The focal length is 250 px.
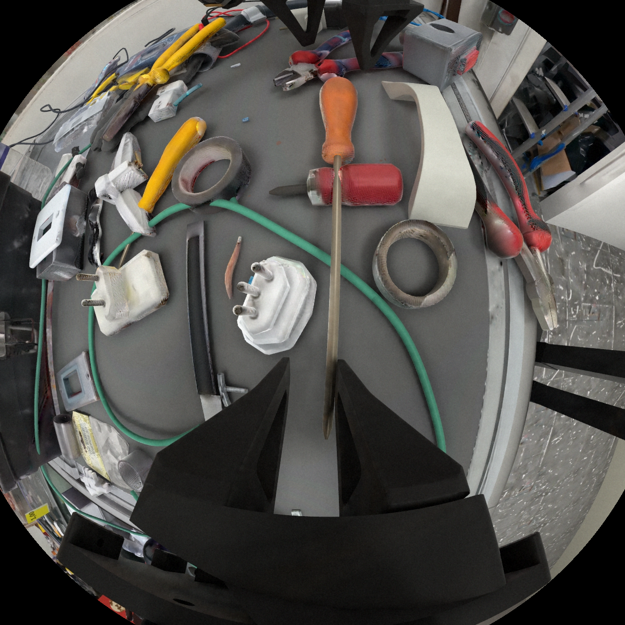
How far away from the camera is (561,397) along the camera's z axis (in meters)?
0.297

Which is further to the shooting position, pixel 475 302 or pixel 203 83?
pixel 203 83

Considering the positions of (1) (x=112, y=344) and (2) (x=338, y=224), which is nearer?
(2) (x=338, y=224)

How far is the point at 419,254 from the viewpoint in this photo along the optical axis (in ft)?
0.464

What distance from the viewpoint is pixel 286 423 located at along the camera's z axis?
14.6 centimetres

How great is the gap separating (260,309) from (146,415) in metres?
0.147

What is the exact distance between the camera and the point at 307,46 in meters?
0.159

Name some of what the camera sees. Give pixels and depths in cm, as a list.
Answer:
- grey switch box (434,63): 11.2 cm
- orange handled screwdriver (339,138): 12.1 cm
- off-white curved handle (438,180): 11.6 cm
- long green wire (43,281): 14.6 cm
- cream plug adapter (140,275): 14.0 cm

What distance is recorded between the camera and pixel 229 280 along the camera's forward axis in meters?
0.149

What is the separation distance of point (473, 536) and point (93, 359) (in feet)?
0.886

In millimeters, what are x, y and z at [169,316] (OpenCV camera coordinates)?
(-103, 3, 158)

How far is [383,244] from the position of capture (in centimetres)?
12.7

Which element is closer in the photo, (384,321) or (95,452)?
(384,321)

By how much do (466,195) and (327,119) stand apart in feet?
0.332

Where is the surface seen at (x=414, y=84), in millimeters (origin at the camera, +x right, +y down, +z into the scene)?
(74, -164, 113)

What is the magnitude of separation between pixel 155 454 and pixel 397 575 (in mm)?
215

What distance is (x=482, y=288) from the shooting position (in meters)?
0.136

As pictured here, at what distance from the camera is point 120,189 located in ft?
0.492
